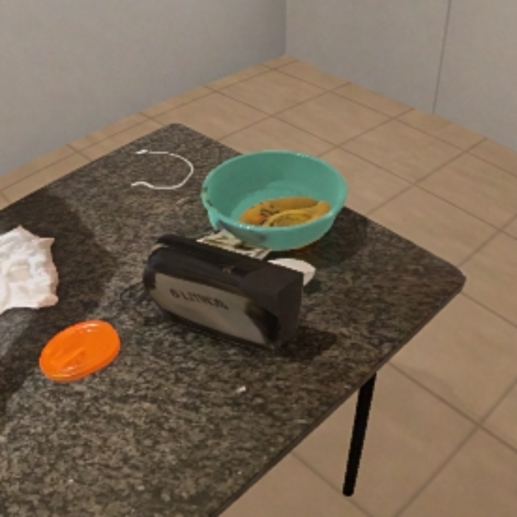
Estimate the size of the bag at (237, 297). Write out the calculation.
Physical span: about 24.3 cm
Edge pixels: (144, 267), (299, 317)
Span in the image = sqrt((299 - 144)^2 + (317 - 267)^2) = 163 px
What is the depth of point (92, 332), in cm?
93.6
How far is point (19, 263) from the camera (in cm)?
103.1
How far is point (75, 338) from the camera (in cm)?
92.7
